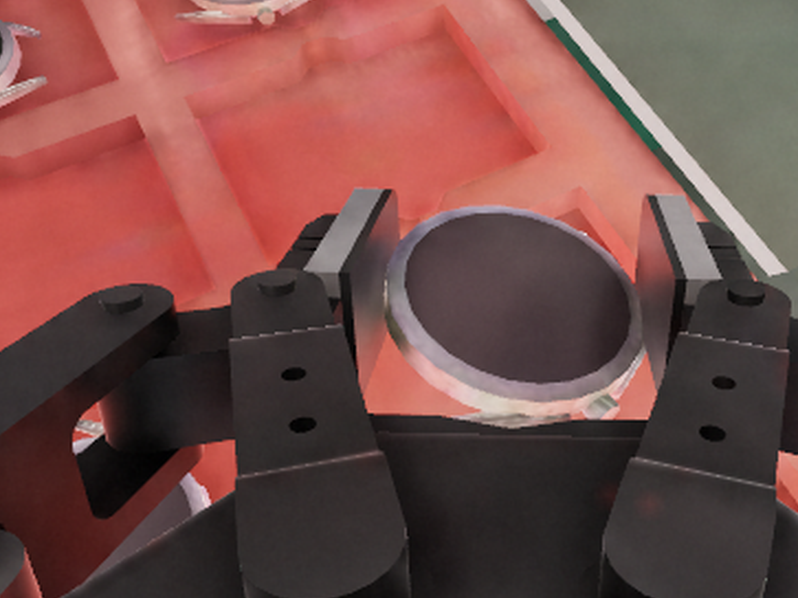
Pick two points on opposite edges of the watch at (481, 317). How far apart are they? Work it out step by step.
True span ≈ 4.5 cm
Edges: (387, 326), (639, 304)
Span in the image = √((639 - 387)² + (326 - 304)²) = 253 px
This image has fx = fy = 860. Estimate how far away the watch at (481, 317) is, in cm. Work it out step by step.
Depth = focal length · true span / span in the image = 860 · 4.5 / 253 = 15.3 cm
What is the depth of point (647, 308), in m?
0.146
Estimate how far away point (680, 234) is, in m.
0.135
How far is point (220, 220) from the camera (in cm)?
24.6
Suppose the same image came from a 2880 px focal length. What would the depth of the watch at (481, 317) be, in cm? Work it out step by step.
Depth = focal length · true span / span in the image = 2880 · 4.5 / 253 = 51.2 cm
